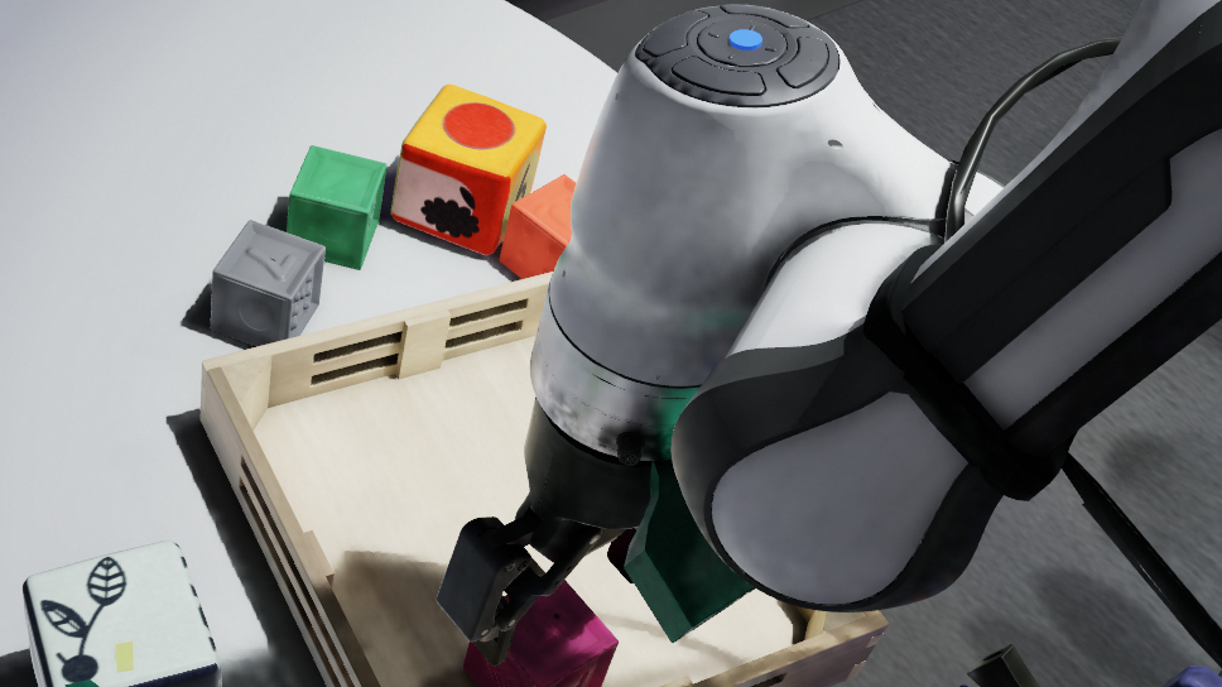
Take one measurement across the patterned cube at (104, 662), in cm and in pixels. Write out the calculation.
Actual span ≈ 8.4 cm
Edge pixels: (36, 681), (210, 633)
Span in pixels = √((210 − 36)² + (681 − 633)²) = 180 px
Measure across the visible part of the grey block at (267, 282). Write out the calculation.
Actual span ≈ 7.4 cm
Edge pixels: (246, 342), (285, 232)
Span in pixels = √((285 − 246)² + (342 − 232)²) = 117 px
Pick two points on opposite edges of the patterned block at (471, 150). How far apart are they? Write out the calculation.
Actual span ≈ 10.2 cm
Edge pixels: (439, 237), (492, 98)
Span in pixels = √((492 − 439)² + (237 − 98)²) = 149 px
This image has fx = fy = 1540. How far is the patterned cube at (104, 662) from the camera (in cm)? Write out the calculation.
Depth = focal length × actual span / span in pixels = 1540 × 8.4 / 180 = 71.9 cm
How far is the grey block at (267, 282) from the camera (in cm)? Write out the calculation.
Depth = focal length × actual span / span in pixels = 1540 × 7.4 / 117 = 97.4 cm
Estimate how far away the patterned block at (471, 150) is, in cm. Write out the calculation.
Depth = focal length × actual span / span in pixels = 1540 × 10.2 / 149 = 105.4 cm
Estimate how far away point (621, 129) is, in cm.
54.5
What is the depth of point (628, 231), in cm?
55.6
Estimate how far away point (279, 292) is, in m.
0.943
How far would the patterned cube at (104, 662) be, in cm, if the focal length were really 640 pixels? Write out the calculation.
Depth = focal length × actual span / span in pixels = 640 × 8.4 / 180 = 29.9 cm
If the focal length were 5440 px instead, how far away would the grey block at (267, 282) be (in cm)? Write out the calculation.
Depth = focal length × actual span / span in pixels = 5440 × 7.4 / 117 = 344.1 cm
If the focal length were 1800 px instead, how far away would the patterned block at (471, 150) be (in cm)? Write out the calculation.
Depth = focal length × actual span / span in pixels = 1800 × 10.2 / 149 = 123.2 cm
